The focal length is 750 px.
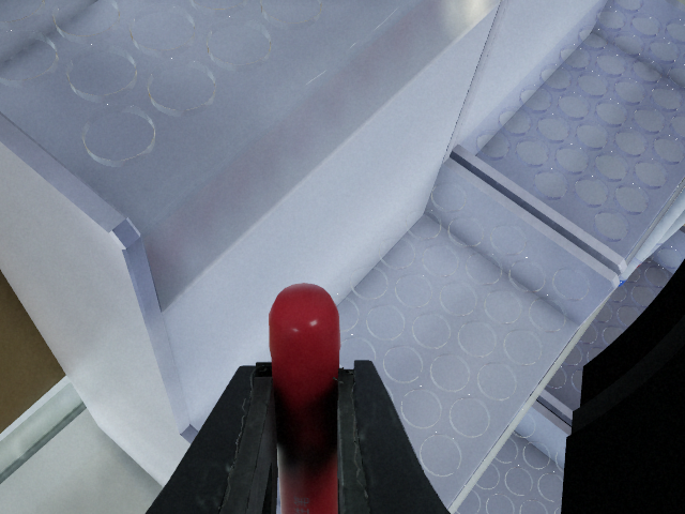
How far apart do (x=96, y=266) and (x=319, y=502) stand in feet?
0.231

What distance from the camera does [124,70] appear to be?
0.198 meters

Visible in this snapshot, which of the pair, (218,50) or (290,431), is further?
(218,50)

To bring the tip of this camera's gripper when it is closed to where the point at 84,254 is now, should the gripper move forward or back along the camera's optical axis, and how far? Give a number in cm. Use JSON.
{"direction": "forward", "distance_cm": 4.4}

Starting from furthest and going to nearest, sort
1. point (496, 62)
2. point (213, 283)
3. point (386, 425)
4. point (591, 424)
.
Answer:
point (496, 62), point (213, 283), point (386, 425), point (591, 424)

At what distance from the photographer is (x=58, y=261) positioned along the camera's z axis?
17.9 centimetres

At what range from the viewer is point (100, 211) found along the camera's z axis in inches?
5.26

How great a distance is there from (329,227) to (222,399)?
0.132 meters

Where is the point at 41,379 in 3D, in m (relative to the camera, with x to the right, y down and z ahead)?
(-0.139, 0.056, 0.345)

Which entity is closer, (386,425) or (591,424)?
(591,424)

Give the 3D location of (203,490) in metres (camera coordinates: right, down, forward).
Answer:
(-0.015, 0.025, 0.079)

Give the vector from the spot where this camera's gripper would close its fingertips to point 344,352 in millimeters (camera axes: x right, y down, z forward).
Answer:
(6, 17, 181)

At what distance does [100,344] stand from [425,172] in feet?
0.440

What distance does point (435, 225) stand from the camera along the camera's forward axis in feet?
1.073

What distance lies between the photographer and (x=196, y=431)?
0.237 m

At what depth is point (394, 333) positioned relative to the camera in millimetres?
300

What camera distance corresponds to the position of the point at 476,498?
0.394 meters

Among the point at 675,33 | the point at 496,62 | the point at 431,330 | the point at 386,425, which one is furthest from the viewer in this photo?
the point at 675,33

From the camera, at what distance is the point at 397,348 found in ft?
0.975

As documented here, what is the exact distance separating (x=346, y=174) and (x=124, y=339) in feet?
0.243

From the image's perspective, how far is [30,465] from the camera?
402 mm

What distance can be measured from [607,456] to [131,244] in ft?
0.412

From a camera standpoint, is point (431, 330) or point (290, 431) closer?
point (290, 431)

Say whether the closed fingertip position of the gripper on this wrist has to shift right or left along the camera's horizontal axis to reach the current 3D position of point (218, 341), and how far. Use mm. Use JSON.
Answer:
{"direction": "left", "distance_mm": 29}

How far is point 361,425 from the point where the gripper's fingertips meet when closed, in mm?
23

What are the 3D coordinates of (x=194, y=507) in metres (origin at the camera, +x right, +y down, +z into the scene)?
(-0.015, 0.025, 0.076)
